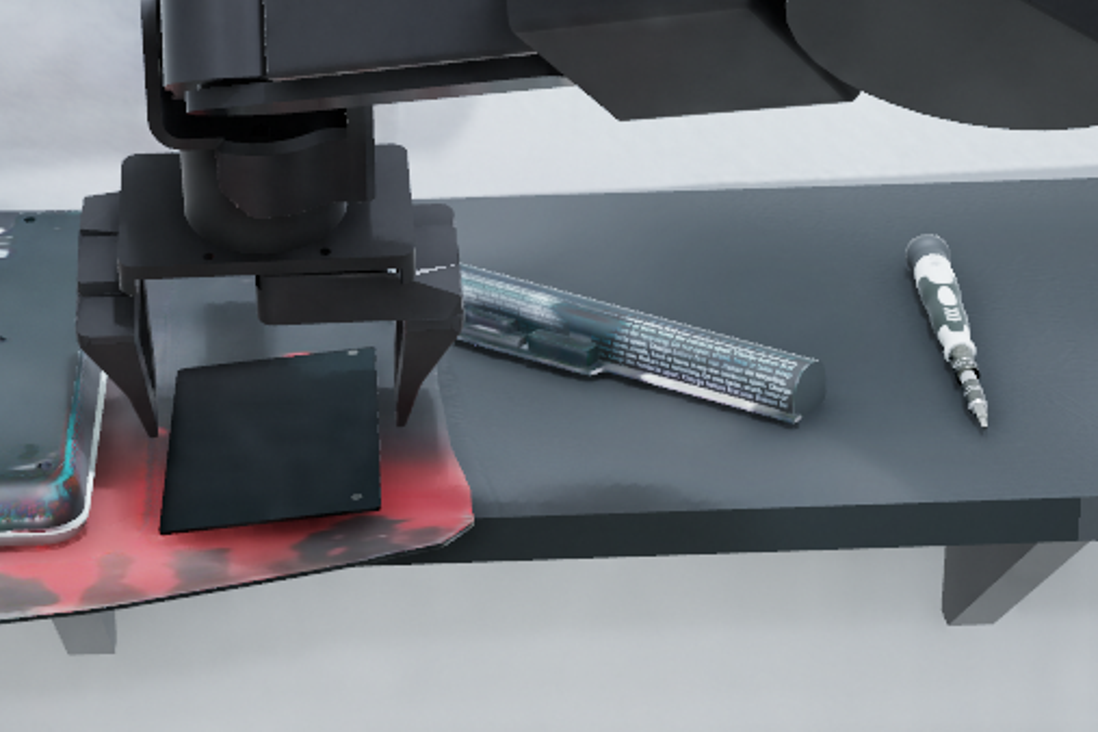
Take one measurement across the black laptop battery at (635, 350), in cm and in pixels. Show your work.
True size ≈ 2.6 cm
Edge pixels: (629, 376), (646, 314)
Apparent size = √((646 - 629)² + (376 - 314)²) = 64 px
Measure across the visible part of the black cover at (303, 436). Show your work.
True size ≈ 7.9 cm
Edge pixels: (167, 452), (378, 428)
Apparent size = √((378 - 167)² + (452 - 428)²) = 212 px
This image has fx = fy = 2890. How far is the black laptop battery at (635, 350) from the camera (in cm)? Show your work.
Distance = focal length · true size / apparent size = 2890 · 2.6 / 64 = 117.4 cm
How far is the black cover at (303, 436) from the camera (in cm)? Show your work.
Distance = focal length · true size / apparent size = 2890 · 7.9 / 212 = 107.7 cm
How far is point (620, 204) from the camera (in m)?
1.304
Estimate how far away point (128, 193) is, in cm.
101.6
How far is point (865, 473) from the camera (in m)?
1.059
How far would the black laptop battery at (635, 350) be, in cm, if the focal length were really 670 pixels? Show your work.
Distance = focal length · true size / apparent size = 670 · 2.6 / 64 = 27.2 cm
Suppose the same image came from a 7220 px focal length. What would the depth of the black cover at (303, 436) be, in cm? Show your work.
Distance = focal length · true size / apparent size = 7220 · 7.9 / 212 = 269.0 cm
